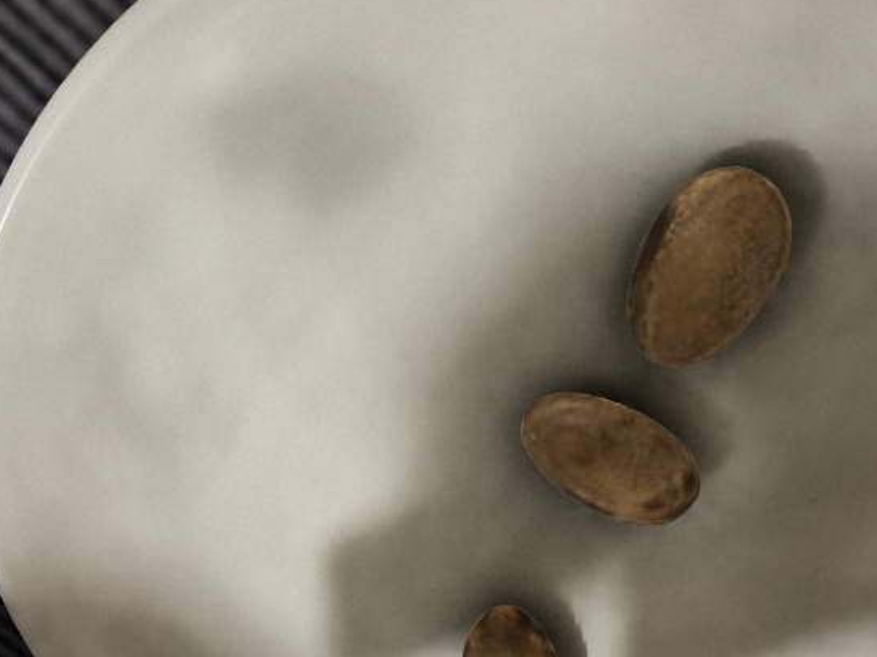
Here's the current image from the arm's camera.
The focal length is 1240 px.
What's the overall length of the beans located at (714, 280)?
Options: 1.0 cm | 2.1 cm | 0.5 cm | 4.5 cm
2.1 cm

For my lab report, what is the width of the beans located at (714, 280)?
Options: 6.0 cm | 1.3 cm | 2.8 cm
1.3 cm

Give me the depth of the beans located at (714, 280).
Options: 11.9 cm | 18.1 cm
11.9 cm

